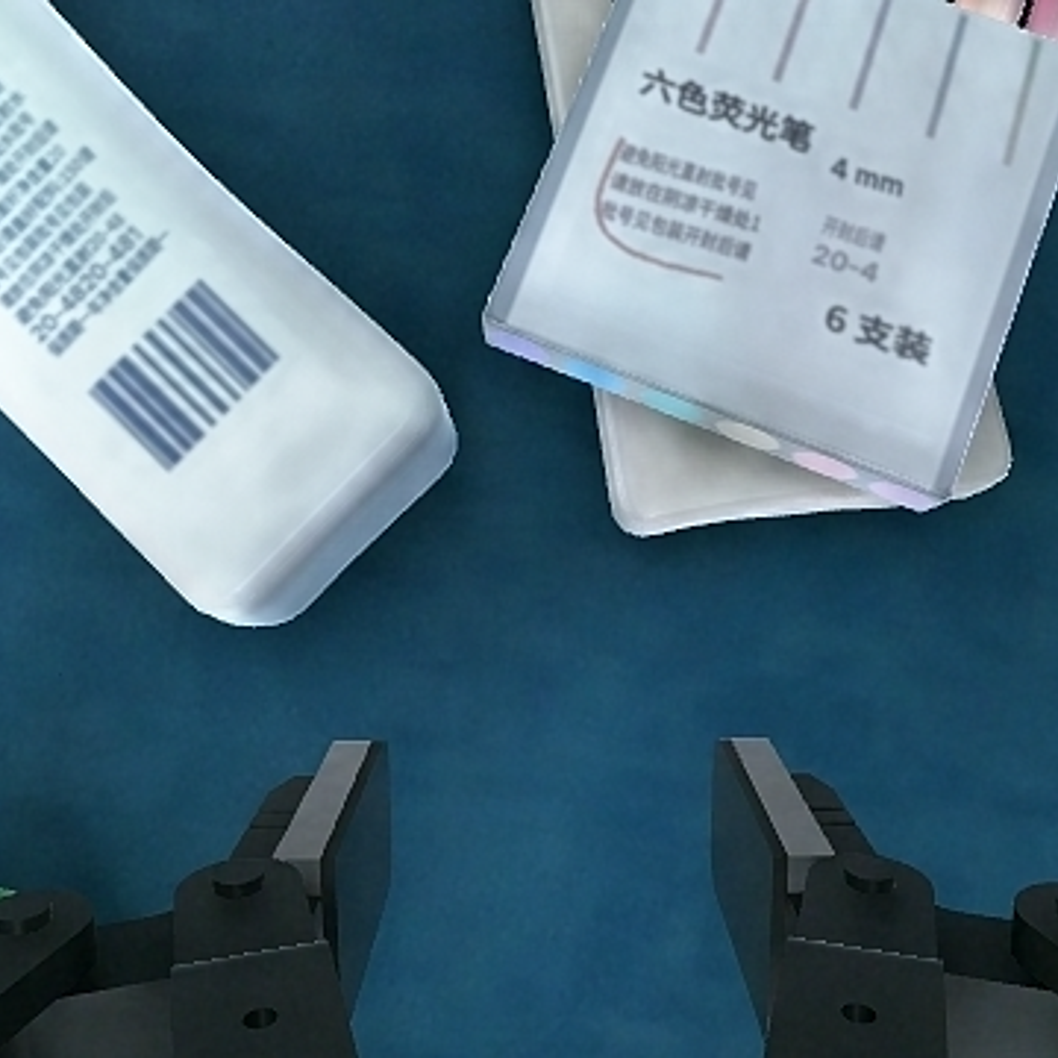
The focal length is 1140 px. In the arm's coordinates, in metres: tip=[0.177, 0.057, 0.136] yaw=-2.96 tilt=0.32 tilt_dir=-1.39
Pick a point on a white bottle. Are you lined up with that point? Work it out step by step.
White bottle: pixel (116, 380)
Spot straight below the gripper: (547, 769)
Gap right in the picture ~ -0.078 m
Gap up in the picture ~ 0.072 m
Picture right, in the arm's axes = (cos(yaw), sin(yaw)) = (cos(-2.96), sin(-2.96)) = (-0.984, -0.181)
Picture up, in the arm's axes = (-sin(yaw), cos(yaw)) = (0.181, -0.984)
Move = gap right * picture right + gap up * picture up = -0.078 * (-0.984, -0.181) + 0.072 * (0.181, -0.984) = (0.090, -0.057) m
Goal = tip + move = (0.177, 0.057) + (0.090, -0.057) = (0.267, 0.000) m
Distance to move = sqrt(0.090**2 + (-0.057)**2) = 0.107 m
Lined up (within 0.02 m)? 0.107 >= 0.02, so no
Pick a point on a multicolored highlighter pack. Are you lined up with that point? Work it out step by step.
Multicolored highlighter pack: pixel (853, 257)
Spot straight below the gripper: (547, 769)
Gap right in the picture ~ 0.058 m
Gap up in the picture ~ 0.098 m
Picture right, in the arm's axes = (cos(yaw), sin(yaw)) = (cos(-2.96), sin(-2.96)) = (-0.984, -0.181)
Picture up, in the arm's axes = (-sin(yaw), cos(yaw)) = (0.181, -0.984)
Move = gap right * picture right + gap up * picture up = 0.058 * (-0.984, -0.181) + 0.098 * (0.181, -0.984) = (-0.039, -0.107) m
Goal = tip + move = (0.177, 0.057) + (-0.039, -0.107) = (0.138, -0.050) m
Distance to move = sqrt((-0.039)**2 + (-0.107)**2) = 0.114 m
Lined up (within 0.02 m)? 0.114 >= 0.02, so no
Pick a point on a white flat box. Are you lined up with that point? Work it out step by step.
White flat box: pixel (739, 483)
Spot straight below the gripper: (547, 769)
Gap right in the picture ~ 0.038 m
Gap up in the picture ~ 0.057 m
Picture right, in the arm's axes = (cos(yaw), sin(yaw)) = (cos(-2.96), sin(-2.96)) = (-0.984, -0.181)
Picture up, in the arm's axes = (-sin(yaw), cos(yaw)) = (0.181, -0.984)
Move = gap right * picture right + gap up * picture up = 0.038 * (-0.984, -0.181) + 0.057 * (0.181, -0.984) = (-0.027, -0.063) m
Goal = tip + move = (0.177, 0.057) + (-0.027, -0.063) = (0.150, -0.006) m
Distance to move = sqrt((-0.027)**2 + (-0.063)**2) = 0.069 m
Lined up (within 0.02 m)? 0.069 >= 0.02, so no
